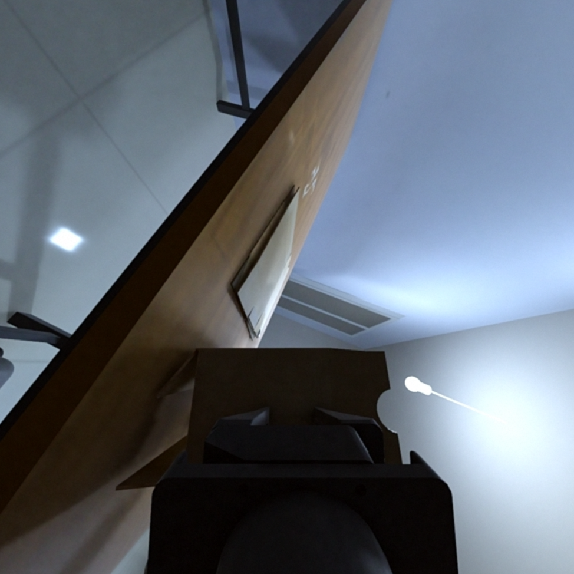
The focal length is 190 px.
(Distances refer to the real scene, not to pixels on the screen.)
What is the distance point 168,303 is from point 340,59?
1.638 feet

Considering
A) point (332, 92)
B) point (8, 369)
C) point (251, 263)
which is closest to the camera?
point (251, 263)

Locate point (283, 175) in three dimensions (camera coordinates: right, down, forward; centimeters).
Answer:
(-0.8, -16.3, 28.6)

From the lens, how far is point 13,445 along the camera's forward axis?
0.097 meters

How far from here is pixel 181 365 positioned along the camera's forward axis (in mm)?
199

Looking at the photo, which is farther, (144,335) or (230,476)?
(144,335)

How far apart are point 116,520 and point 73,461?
15.3 centimetres

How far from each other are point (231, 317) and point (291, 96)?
0.301 meters

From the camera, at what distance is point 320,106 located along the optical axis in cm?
34.2

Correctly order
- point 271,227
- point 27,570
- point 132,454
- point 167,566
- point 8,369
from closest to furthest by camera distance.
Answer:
point 167,566
point 27,570
point 132,454
point 271,227
point 8,369

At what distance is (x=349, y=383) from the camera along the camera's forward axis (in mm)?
171

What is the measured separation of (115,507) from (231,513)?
231mm

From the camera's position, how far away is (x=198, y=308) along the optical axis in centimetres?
19.1

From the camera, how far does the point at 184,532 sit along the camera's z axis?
6.2 centimetres

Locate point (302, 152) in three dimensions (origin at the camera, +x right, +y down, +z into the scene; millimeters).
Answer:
(25, -231, 337)

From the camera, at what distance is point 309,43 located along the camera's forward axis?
13.76 inches

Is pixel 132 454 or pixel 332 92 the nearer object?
pixel 132 454

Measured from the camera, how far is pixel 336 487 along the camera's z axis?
0.210ft

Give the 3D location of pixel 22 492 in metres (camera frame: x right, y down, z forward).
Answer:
(-0.135, 0.105, 0.092)

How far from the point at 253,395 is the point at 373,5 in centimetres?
80.0

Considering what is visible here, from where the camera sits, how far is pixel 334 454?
0.244 ft

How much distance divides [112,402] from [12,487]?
0.148 feet

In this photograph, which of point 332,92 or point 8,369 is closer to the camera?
point 332,92
